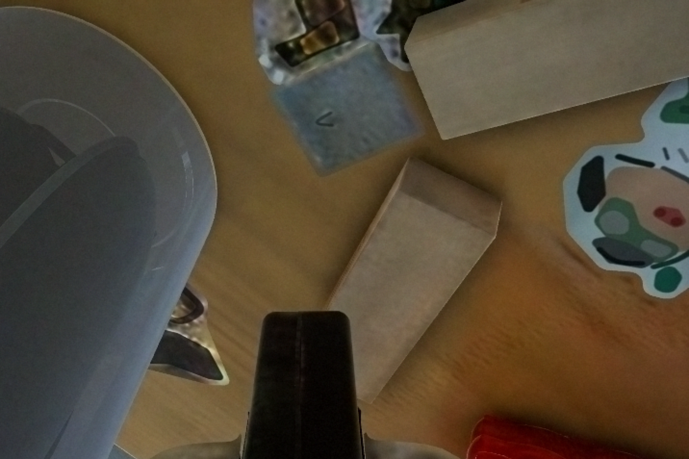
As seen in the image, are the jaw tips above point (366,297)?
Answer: No.
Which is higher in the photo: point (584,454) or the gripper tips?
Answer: In the photo, the gripper tips appear higher than point (584,454).
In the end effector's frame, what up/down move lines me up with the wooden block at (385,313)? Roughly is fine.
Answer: The gripper should go 4 cm down.
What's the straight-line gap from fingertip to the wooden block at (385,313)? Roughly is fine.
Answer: approx 10 cm
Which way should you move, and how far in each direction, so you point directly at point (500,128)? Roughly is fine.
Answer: Roughly 4 cm right and 1 cm up.
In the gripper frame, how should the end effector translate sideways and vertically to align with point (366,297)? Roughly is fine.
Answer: It's 1 cm right and 3 cm down.
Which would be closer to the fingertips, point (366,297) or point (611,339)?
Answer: I'd say point (366,297).
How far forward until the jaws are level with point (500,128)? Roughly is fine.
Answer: It's 8 cm.
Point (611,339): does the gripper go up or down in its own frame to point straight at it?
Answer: Move the gripper down.
